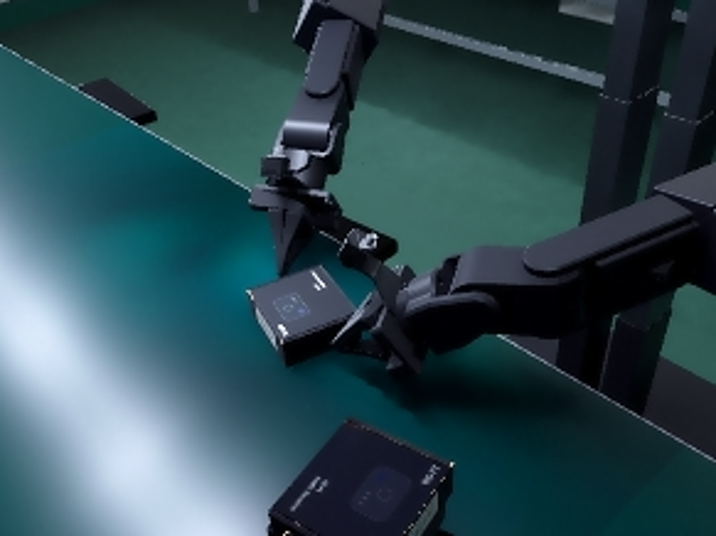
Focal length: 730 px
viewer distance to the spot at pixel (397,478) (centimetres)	52.4
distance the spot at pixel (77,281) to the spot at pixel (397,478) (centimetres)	57.8
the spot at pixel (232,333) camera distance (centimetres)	82.9
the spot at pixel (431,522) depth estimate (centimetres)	53.2
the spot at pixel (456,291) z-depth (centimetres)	63.8
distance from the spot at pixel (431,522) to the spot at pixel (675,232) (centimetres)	32.0
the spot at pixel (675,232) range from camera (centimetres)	63.2
